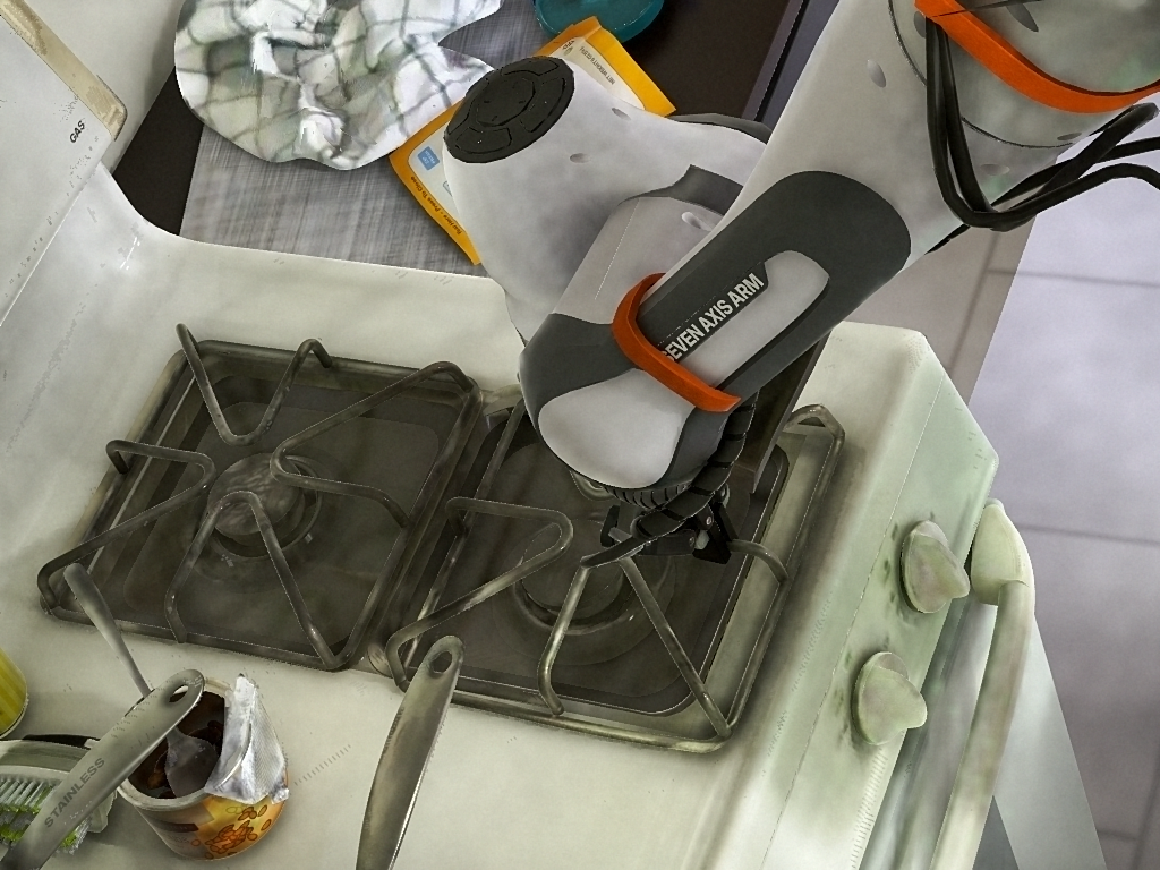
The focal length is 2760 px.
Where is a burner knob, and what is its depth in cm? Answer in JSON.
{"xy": [871, 694], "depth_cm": 154.6}
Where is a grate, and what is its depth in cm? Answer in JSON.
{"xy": [812, 414], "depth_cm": 156.5}
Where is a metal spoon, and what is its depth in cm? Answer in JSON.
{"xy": [90, 593], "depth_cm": 156.6}
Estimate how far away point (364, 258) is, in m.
2.030
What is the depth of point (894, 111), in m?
1.049
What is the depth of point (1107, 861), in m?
2.399
